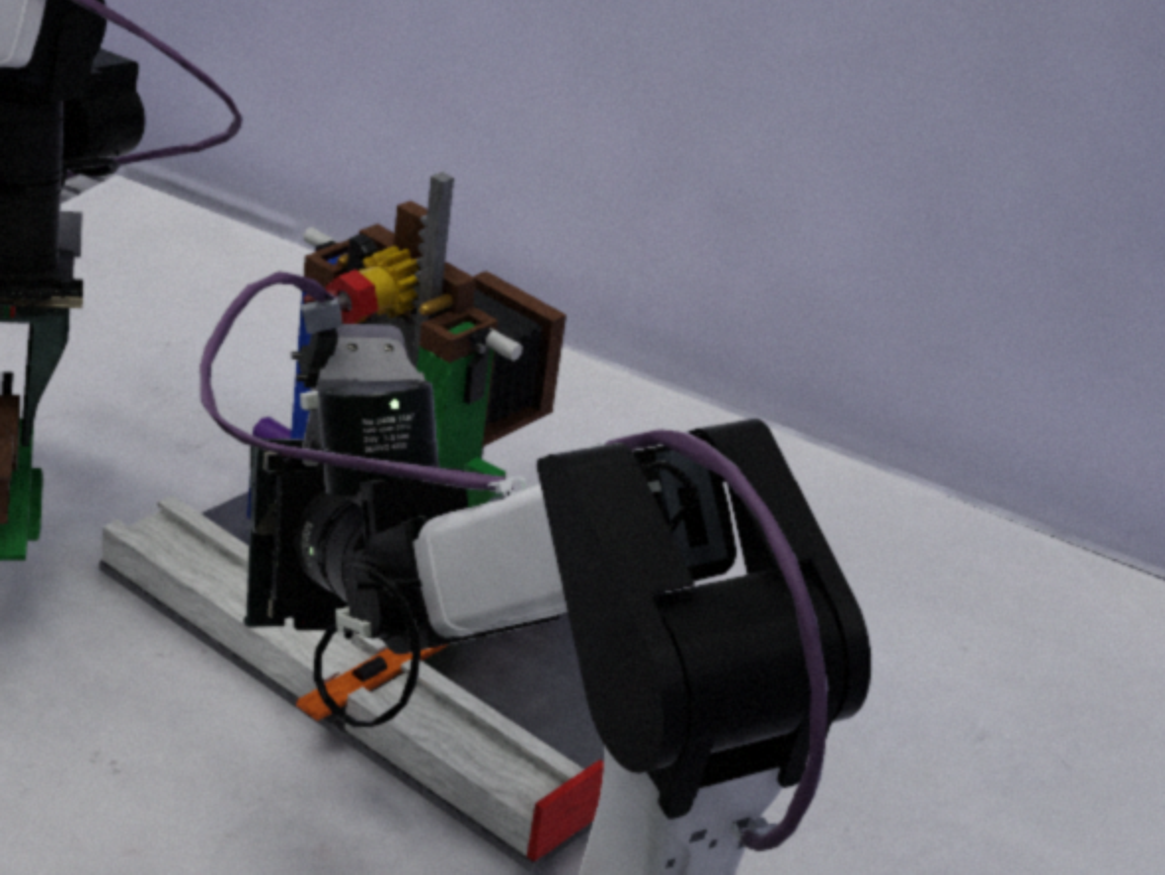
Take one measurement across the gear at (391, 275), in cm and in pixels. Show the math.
True span ≈ 4.0 cm
Opposite edges: (381, 251), (407, 311)
Apparent span = sqrt((407 - 381)^2 + (311 - 251)^2) = 65 px
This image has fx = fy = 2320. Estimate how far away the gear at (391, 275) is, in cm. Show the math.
Distance from the camera = focal length * true span / apparent span = 2320 * 4.0 / 65 = 142.8 cm
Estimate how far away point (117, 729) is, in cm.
135.6
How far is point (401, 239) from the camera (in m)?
1.410
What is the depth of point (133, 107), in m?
1.450
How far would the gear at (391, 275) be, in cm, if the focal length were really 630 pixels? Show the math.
Distance from the camera = focal length * true span / apparent span = 630 * 4.0 / 65 = 38.8 cm
